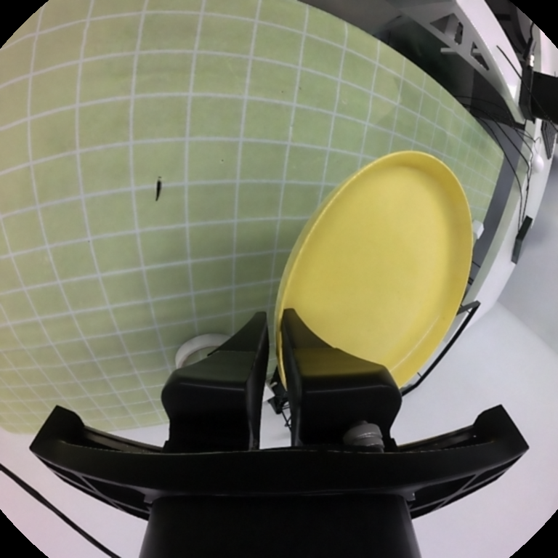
In camera coordinates, the white tape roll at <193, 346> has a depth of 28.3 cm.
Checking pixel <214, 115> against pixel <468, 413>, the one with less depth is pixel <214, 115>.
With pixel <42, 319> set to zero depth, pixel <495, 251> sits at 35.4 cm.
The depth of pixel <272, 251> is 27.6 cm.
Seen from the camera, pixel <59, 320> lies at a depth of 19.7 cm.
The depth of pixel <251, 103> is 17.8 cm.
Between pixel <495, 251> and the white tape roll at <193, 346>, the distance is 80.0 cm.
